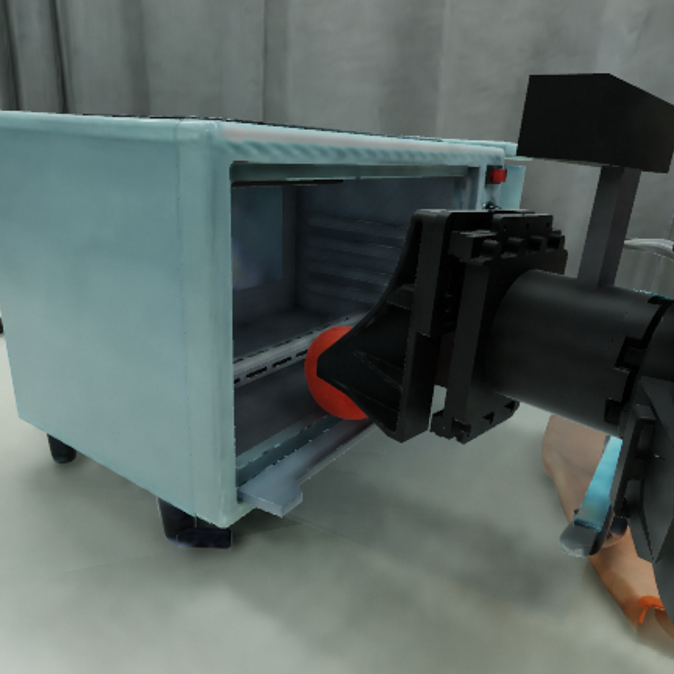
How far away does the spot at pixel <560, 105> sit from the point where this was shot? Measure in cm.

approx. 17.2 cm

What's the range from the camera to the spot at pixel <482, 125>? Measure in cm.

approx. 96.1 cm

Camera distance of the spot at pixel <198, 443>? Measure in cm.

approx. 24.5 cm

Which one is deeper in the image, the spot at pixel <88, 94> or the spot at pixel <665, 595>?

the spot at pixel <88, 94>

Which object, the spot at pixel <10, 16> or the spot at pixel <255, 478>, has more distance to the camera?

the spot at pixel <10, 16>

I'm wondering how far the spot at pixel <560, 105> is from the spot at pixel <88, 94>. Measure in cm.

approx. 151.3 cm

